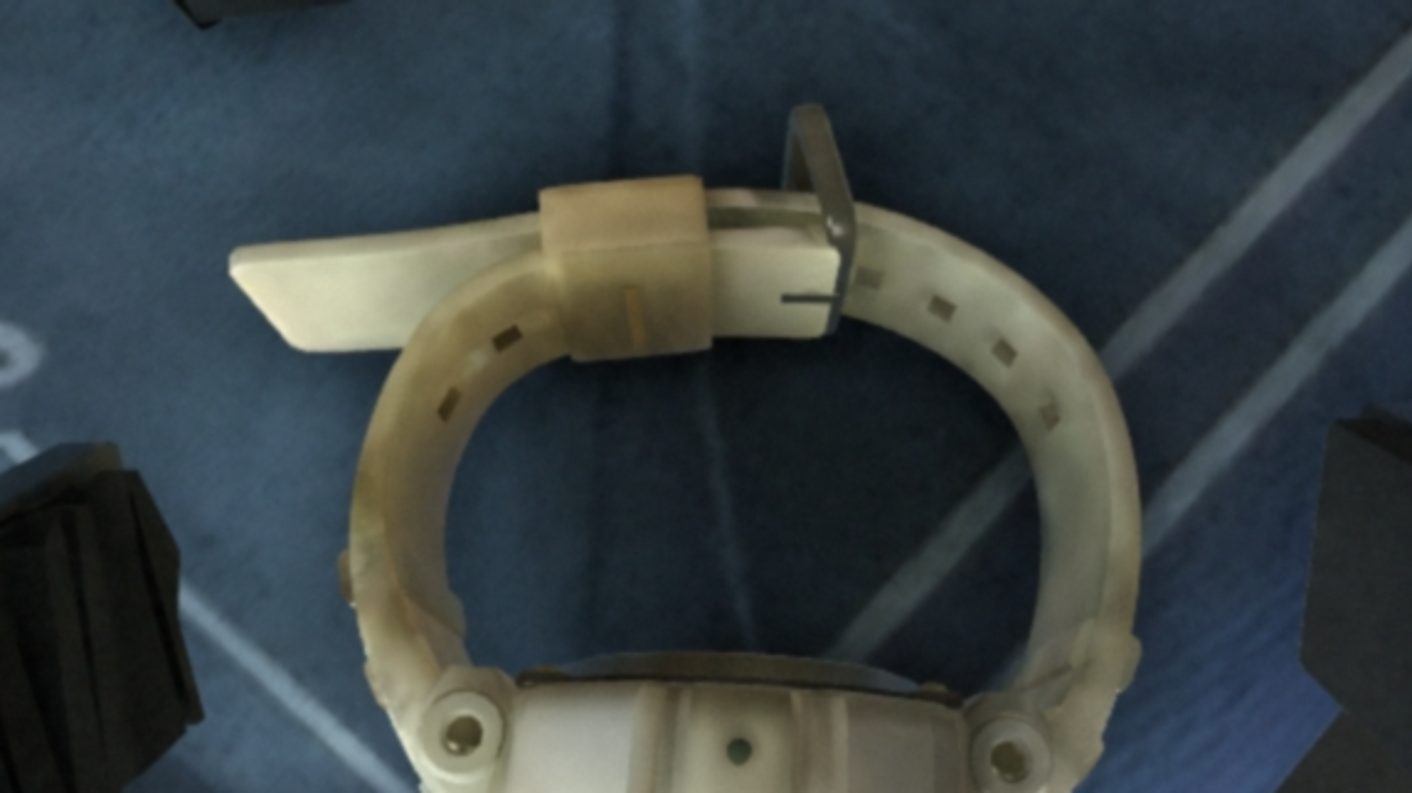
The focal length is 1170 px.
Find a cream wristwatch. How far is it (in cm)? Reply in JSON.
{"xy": [501, 774], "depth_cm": 8.0}
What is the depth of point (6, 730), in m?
0.06
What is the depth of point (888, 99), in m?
0.12
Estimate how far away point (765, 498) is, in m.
0.12
